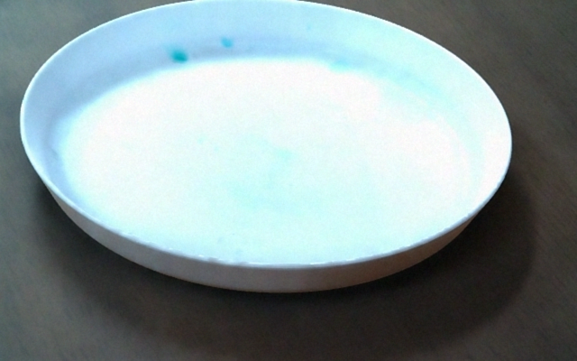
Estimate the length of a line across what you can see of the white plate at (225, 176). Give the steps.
Physical size ~ 18.4 cm
Edge pixels: (24, 146), (511, 146)
Size in pixels = 511 - 24 = 487 px
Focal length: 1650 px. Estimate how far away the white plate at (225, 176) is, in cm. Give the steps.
Distance from the camera = focal length * physical size / size in pixels = 1650 * 18.4 / 487 = 62.3 cm
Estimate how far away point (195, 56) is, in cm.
69.5
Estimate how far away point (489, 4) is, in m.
0.763
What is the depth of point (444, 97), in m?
0.671
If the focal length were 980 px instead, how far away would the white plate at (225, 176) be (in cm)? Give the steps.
Distance from the camera = focal length * physical size / size in pixels = 980 * 18.4 / 487 = 37.0 cm
